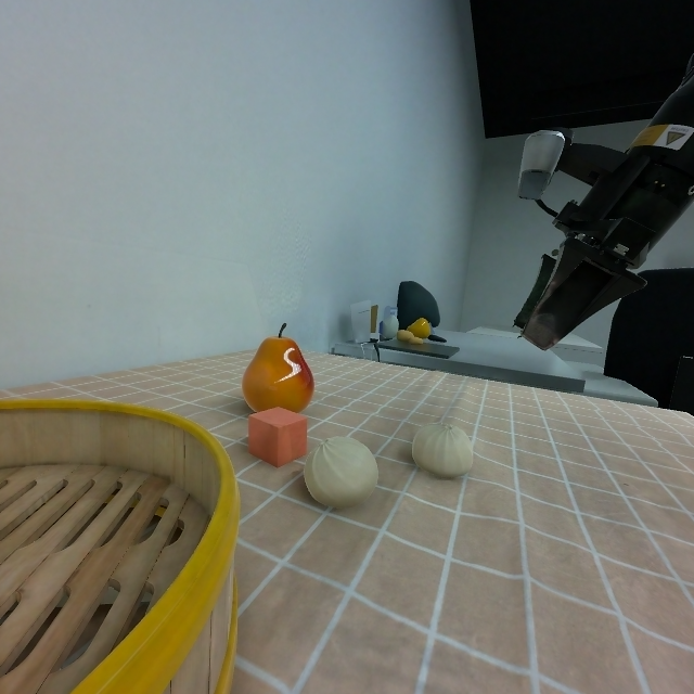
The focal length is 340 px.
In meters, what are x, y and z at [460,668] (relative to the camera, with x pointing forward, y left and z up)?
(0.133, -0.044, -0.125)

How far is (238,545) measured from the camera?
18.6 centimetres

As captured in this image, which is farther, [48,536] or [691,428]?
[691,428]

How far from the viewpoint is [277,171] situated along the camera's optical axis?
2.605 feet

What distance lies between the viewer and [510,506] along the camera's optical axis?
23.8 centimetres

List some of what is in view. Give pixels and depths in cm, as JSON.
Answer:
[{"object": "dark grey slab", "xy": [406, 346], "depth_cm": 114.3}, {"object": "orange pear", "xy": [272, 384], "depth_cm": 35.1}, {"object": "bun", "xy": [436, 445], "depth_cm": 27.6}, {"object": "coral cube", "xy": [283, 446], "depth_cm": 27.3}]

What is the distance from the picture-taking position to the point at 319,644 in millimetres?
137

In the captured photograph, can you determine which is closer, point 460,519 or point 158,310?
point 460,519

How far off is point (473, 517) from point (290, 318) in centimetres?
76.1

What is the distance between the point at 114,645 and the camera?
107 mm

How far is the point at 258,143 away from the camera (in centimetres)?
72.8

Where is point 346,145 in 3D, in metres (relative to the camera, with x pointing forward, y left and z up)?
(1.079, 0.002, 0.635)

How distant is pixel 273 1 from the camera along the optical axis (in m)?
0.71

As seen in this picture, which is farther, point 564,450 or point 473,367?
point 473,367

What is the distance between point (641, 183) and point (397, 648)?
31.3cm

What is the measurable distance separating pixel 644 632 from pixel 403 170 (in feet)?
5.79

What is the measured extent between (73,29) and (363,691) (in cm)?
67.9

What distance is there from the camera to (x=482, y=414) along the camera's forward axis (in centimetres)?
44.8
